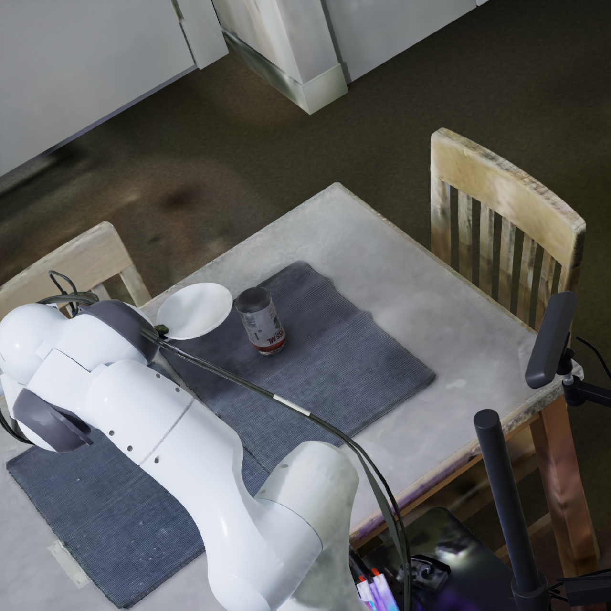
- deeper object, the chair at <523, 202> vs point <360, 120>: Point <360, 120>
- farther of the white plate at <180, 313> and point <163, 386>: The white plate at <180, 313>
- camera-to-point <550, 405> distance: 2.43 m
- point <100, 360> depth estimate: 1.84 m
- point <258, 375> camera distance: 2.56 m
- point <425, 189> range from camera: 3.99 m
